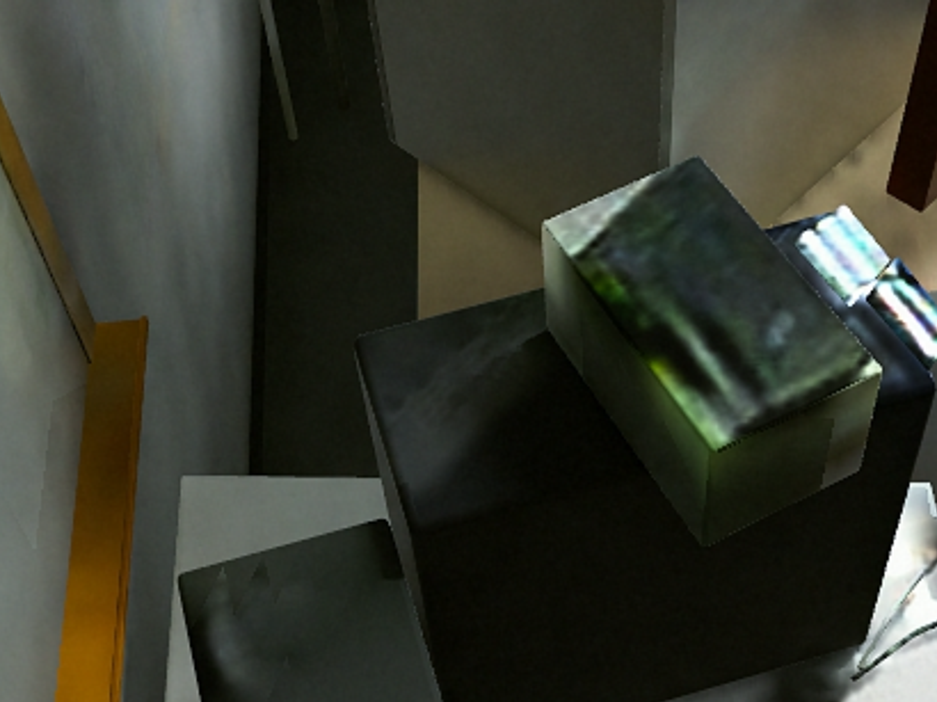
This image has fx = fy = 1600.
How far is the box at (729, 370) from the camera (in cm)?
110.8
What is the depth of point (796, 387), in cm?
102.3
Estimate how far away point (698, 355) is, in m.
1.044
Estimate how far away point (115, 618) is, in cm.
134.4
